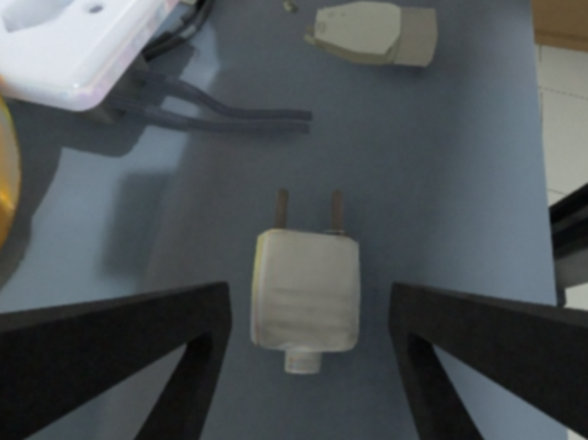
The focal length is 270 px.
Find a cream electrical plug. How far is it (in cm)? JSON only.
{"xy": [370, 34], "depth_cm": 12.4}
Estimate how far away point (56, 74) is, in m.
0.079
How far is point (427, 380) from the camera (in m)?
0.055
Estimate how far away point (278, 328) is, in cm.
7.4
